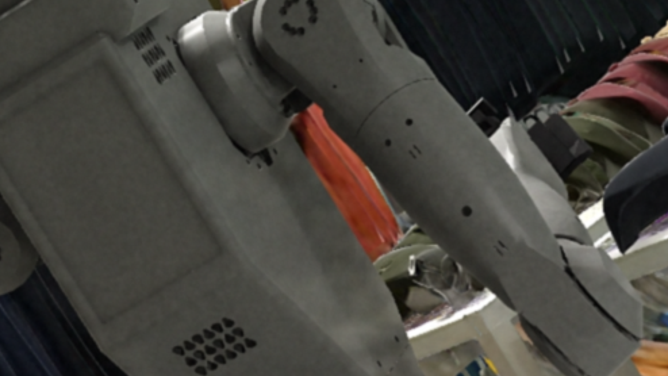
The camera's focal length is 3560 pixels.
Who is nearer to the camera, pixel (246, 226) or pixel (633, 87)?

pixel (246, 226)

Is pixel (505, 372) more than 6 feet from where the picture was taken? Reply YES or NO.

YES

Where along the depth axis is pixel (258, 119), counting from the camera (feet)?

12.2

Can you tell how far pixel (537, 302) is from the camera (feet)?

11.6

